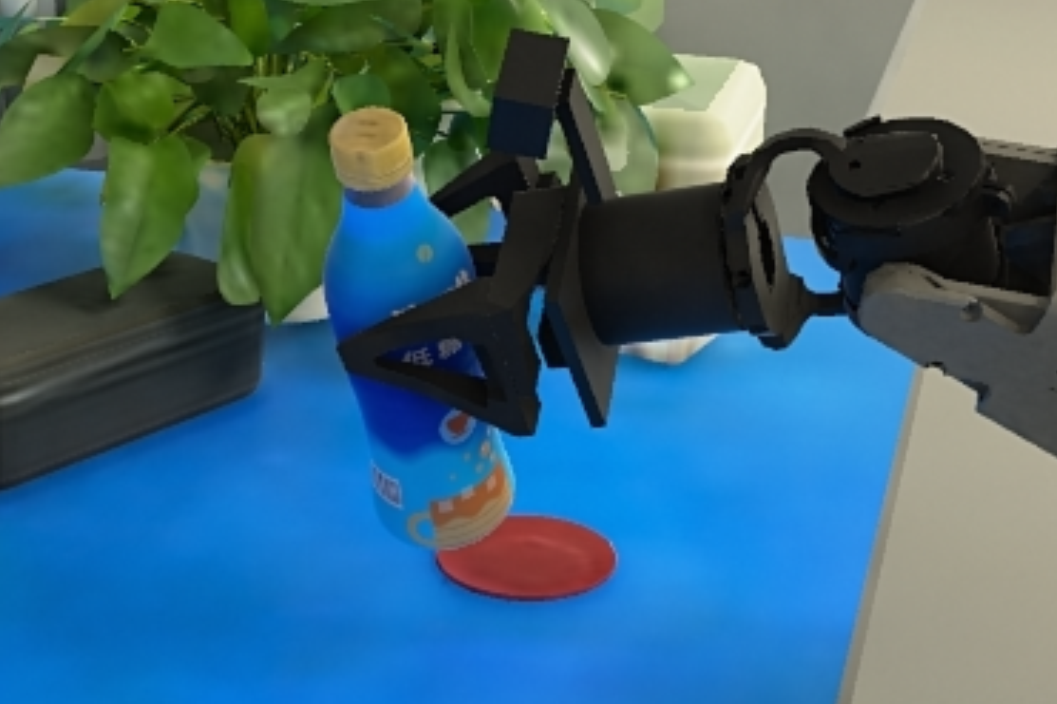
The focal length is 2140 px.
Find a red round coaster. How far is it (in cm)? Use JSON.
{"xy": [505, 568], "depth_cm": 101.0}
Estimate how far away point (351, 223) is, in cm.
81.3
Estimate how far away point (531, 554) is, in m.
1.024
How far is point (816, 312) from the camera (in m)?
0.825
